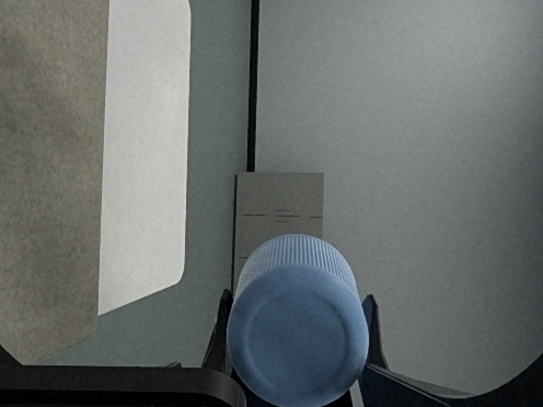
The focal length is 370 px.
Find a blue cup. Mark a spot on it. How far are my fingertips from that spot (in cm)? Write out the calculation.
Where the fingertips would meet: at (272, 372), depth ~ 15.2 cm
Blue cup: at (296, 307), depth ~ 14.6 cm
Ahead = object depth - fingertip depth = 14.6 - 15.2 = -0.6 cm
Right of the fingertips ~ 0.9 cm
Down from the fingertips ~ -2.8 cm
Total distance = sqrt(ahead**2 + right**2 + down**2) = sqrt((-0.6)**2 + 0.9**2 + (-2.8)**2) = 3.0 cm
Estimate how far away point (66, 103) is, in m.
0.386
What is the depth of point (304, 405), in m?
0.145
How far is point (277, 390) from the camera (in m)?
0.145
